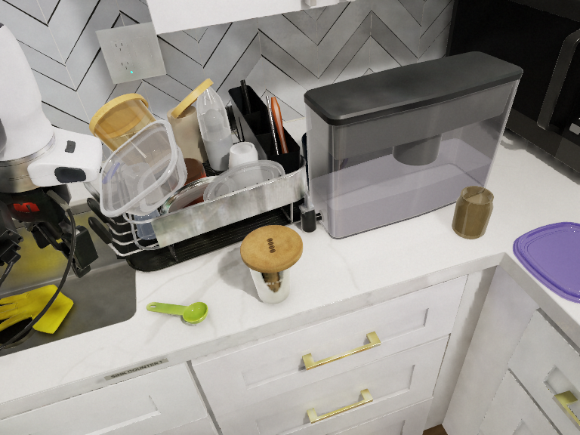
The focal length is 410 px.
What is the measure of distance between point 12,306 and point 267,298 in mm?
715

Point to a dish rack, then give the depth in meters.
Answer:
(208, 221), 0.723 meters

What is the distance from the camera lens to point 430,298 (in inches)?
30.66

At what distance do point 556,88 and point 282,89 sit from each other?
620 mm

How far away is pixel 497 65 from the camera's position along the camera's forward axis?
2.335 feet

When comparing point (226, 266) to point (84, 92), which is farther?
point (84, 92)

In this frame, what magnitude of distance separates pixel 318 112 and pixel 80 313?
749 mm

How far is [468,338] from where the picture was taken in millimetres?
973

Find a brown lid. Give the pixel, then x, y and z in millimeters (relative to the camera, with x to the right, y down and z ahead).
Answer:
(284, 244), at (-9, 41, 638)

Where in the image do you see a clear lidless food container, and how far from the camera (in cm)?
(141, 163), 69.9 cm

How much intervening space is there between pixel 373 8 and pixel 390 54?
137 mm

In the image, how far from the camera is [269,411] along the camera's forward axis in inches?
33.93

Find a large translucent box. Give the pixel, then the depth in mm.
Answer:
[422, 152], 710 mm

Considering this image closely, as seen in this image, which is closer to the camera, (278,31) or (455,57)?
(455,57)

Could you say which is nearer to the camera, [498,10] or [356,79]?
[356,79]

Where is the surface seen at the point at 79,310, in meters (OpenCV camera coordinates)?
(-0.503, 0.223, 0.992)

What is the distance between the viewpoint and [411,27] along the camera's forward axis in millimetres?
1103

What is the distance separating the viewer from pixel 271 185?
0.735 meters

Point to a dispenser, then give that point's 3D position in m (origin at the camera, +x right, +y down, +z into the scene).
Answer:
[347, 103], at (0.090, -0.177, 0.645)

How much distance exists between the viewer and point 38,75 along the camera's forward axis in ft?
3.001

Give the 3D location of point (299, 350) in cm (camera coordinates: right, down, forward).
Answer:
(1.7, 24.0, 74.7)

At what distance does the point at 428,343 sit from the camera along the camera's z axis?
882 millimetres
